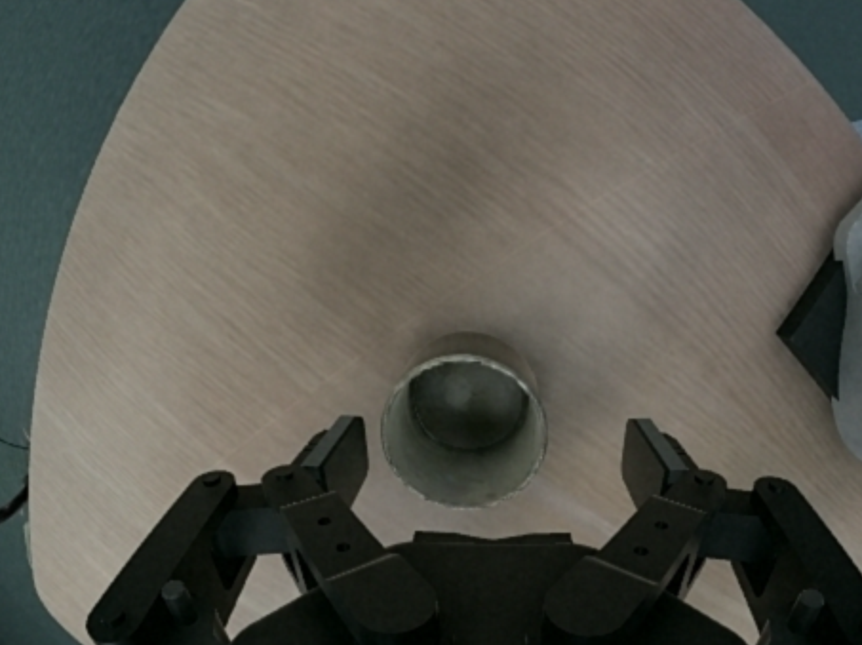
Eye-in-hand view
How about the cup at (480,400), does it exceed 4 inches across?
A: Yes
B: No
Answer: B
What's the distance from my viewpoint to the cup at (480,400)?
A: 4 inches
B: 7 inches
Answer: B
